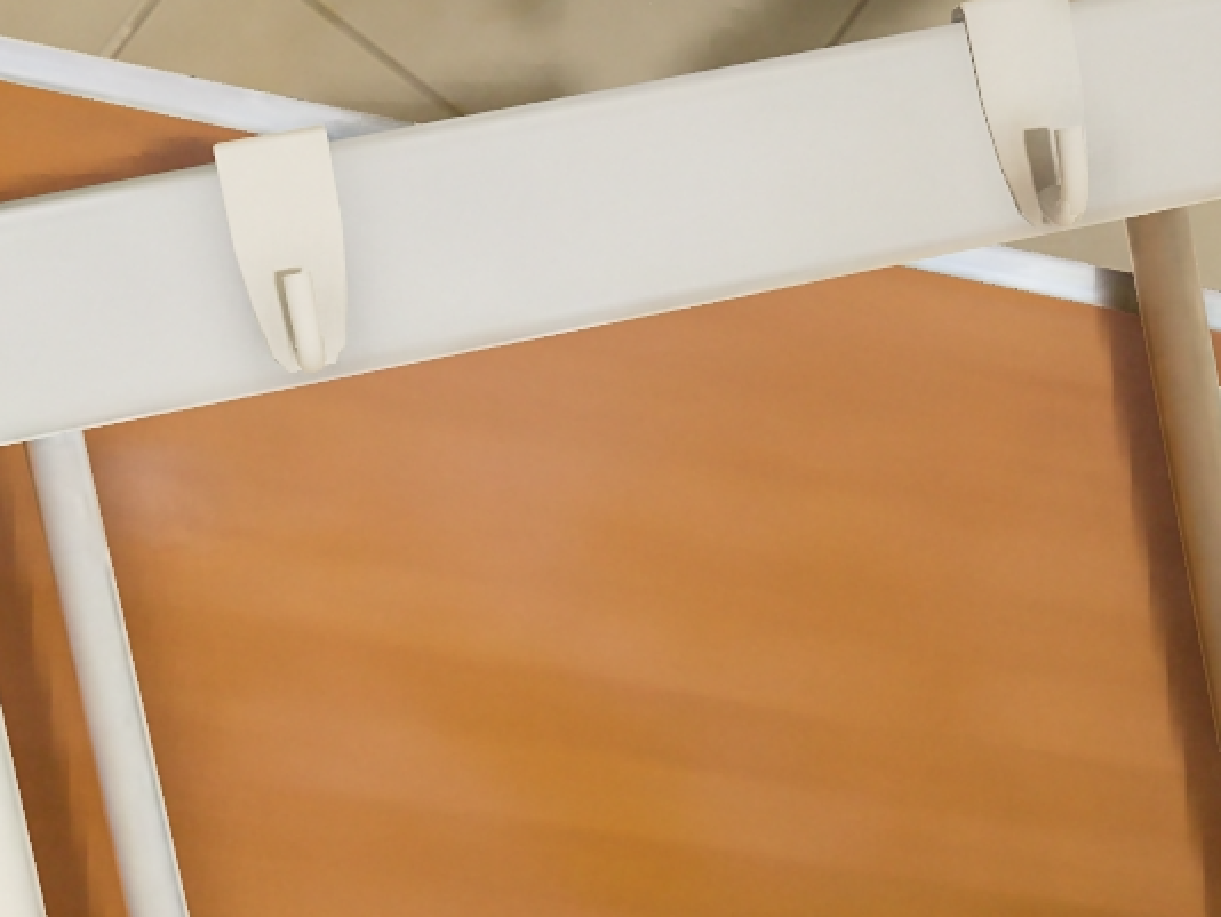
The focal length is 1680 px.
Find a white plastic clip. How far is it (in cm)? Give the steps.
Location: (1023, 44)
Opposite edges: (985, 118), (1083, 102)
Size in pixels = sqrt((1083 - 985)**2 + (118 - 102)**2) = 99 px
Actual size ~ 1.6 cm
Distance from the camera = focal length * actual size / size in pixels = 1680 * 1.6 / 99 = 27.2 cm
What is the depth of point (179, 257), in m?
0.250
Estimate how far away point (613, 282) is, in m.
0.258
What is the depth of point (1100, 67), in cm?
26.5
